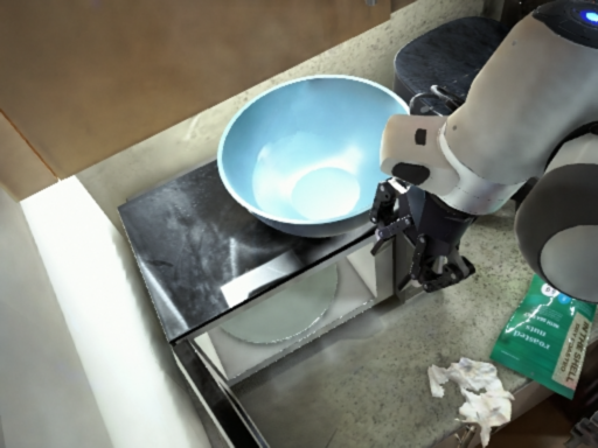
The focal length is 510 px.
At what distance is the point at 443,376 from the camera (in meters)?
0.91

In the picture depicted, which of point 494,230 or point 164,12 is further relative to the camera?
point 494,230

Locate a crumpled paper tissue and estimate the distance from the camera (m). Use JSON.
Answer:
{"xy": [468, 371], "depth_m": 0.902}

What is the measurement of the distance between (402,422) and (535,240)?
64.5 cm

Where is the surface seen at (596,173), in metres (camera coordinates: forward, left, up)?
(0.314, -0.184, 0.031)

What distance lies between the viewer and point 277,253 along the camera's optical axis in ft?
2.58

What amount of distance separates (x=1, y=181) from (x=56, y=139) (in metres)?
0.07

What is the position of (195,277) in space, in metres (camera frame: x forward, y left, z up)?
(0.784, 0.160, -0.082)

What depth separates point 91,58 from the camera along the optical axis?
443mm

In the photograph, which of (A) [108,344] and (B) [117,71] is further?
(A) [108,344]

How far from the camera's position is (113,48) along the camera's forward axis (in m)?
0.45

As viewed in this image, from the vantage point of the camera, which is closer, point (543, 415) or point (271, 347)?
point (271, 347)

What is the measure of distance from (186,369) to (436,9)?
0.82 metres

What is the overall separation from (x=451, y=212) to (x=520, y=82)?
0.473ft

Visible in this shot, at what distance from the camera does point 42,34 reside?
16.11 inches

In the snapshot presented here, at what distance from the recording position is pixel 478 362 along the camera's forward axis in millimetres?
900

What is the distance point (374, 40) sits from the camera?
0.99 meters

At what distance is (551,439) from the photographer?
160.5 cm
